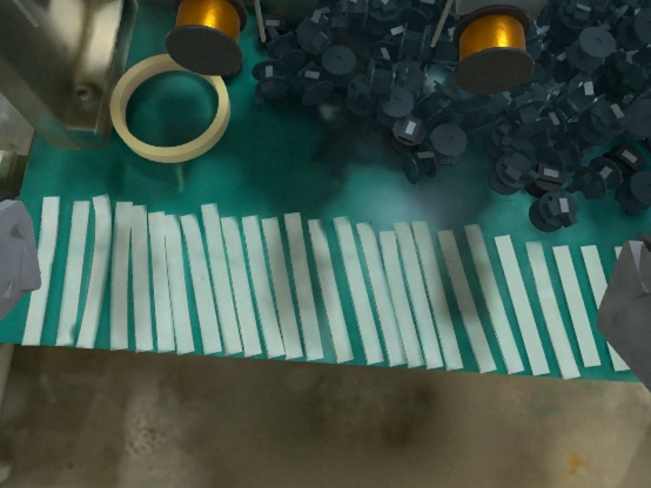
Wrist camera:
How far does the camera sit from the spot at (140, 320)?
About 14.8 inches.
Is the spot at (639, 377) less than 5 inches from the camera?
Yes.
is the camera less than 12 inches away from the beige ring at (118, 116)
No.
What's the z-distance of the spot at (227, 303) from the camera?
About 15.1 inches.
Which is closer to where the photo was taken from, the spot at (454, 238) or the spot at (487, 59)?
The spot at (487, 59).
